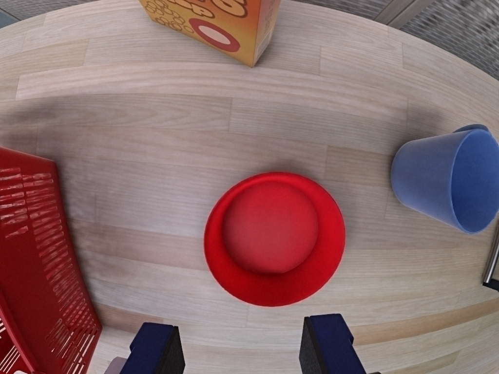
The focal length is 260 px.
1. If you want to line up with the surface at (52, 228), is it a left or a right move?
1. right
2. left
2
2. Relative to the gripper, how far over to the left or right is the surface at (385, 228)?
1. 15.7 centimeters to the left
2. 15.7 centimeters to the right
2
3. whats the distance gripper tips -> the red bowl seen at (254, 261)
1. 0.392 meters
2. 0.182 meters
2
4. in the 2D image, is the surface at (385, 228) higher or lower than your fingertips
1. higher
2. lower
1
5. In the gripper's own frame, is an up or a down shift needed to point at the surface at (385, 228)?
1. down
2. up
1
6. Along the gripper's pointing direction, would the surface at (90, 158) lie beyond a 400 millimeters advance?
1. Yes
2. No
2
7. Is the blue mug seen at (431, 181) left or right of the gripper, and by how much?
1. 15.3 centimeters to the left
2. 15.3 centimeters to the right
2
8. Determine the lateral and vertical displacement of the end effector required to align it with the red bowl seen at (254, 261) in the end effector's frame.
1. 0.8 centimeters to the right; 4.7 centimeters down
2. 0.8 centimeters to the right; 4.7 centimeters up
1
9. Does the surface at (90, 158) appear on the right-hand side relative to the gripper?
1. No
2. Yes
1
